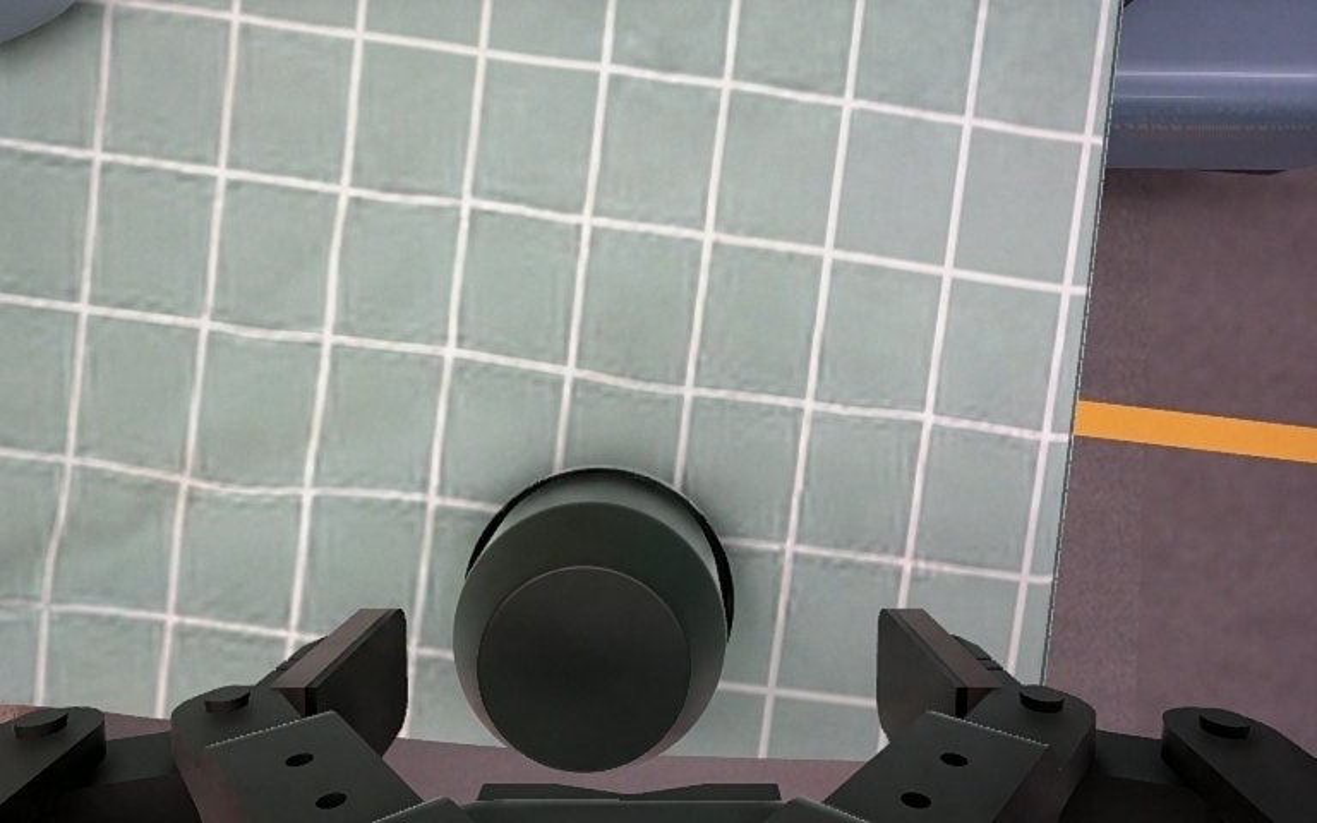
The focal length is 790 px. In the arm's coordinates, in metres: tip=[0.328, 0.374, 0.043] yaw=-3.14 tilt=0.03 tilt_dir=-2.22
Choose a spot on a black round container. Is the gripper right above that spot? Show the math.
Black round container: at (601, 607)
Going straight down, the gripper lands at: (642, 597)
Error right in the picture ≈ -0.010 m
Error up in the picture ≈ -0.002 m
Picture right, in the arm's axes = (cos(yaw), sin(yaw)) = (cos(-3.14), sin(-3.14)) = (-1.000, -0.002)
Picture up, in the arm's axes = (-sin(yaw), cos(yaw)) = (0.002, -1.000)
Move = error right × picture right + error up × picture up = -0.010 × (-1.000, -0.002) + (-0.002) × (0.002, -1.000) = (0.010, 0.002) m
Target = tip + move = (0.328, 0.374) + (0.010, 0.002) = (0.338, 0.376) m
Distance to move = √(0.010² + 0.002²) = 0.010 m
Lined up (within 0.02 m)? 0.010 < 0.02, so yes
